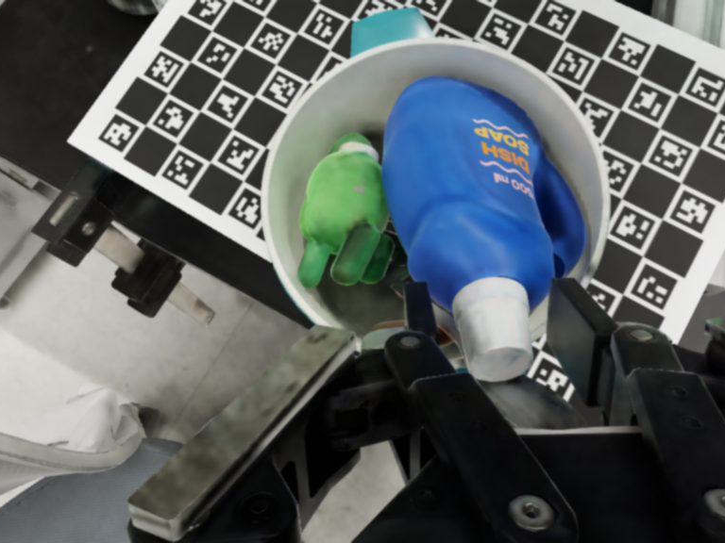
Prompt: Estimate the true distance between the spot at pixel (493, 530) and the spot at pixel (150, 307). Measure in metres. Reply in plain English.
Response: The segment joining the spot at pixel (493, 530) and the spot at pixel (150, 307) has a length of 0.356 m.

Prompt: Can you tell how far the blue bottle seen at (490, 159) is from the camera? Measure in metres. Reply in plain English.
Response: The z-distance from the camera to the blue bottle seen at (490, 159) is 0.194 m.

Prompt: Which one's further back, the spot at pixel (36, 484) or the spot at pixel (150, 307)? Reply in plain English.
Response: Between the spot at pixel (150, 307) and the spot at pixel (36, 484), the one that lies farther from the camera is the spot at pixel (36, 484).

